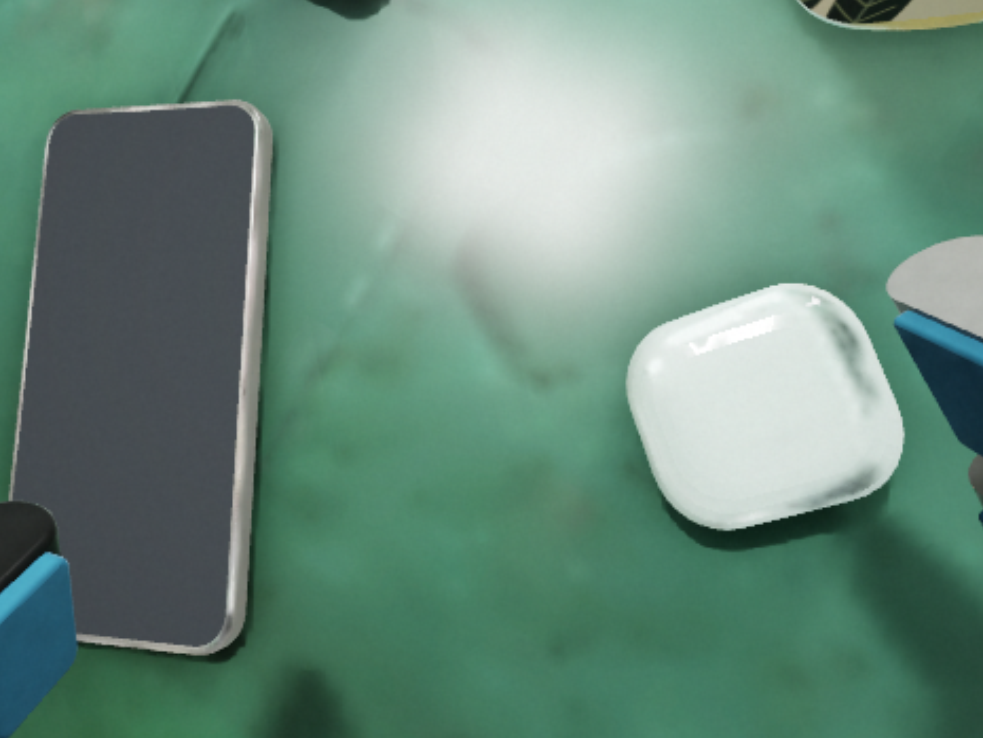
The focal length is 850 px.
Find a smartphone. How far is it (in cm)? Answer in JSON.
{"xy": [134, 259], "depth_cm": 25.3}
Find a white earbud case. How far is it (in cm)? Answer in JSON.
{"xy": [738, 404], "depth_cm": 18.8}
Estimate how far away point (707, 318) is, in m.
0.196
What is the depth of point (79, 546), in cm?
24.2
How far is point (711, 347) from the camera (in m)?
0.192
